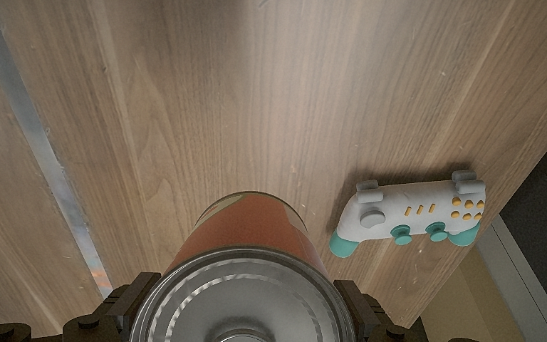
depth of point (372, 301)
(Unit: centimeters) 13.6 cm
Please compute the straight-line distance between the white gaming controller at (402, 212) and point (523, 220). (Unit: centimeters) 49.6 cm
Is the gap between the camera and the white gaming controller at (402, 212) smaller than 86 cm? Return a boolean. True
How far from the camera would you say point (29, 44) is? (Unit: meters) 0.276 m
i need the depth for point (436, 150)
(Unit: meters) 0.363 m
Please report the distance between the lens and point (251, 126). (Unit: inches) 13.2 in
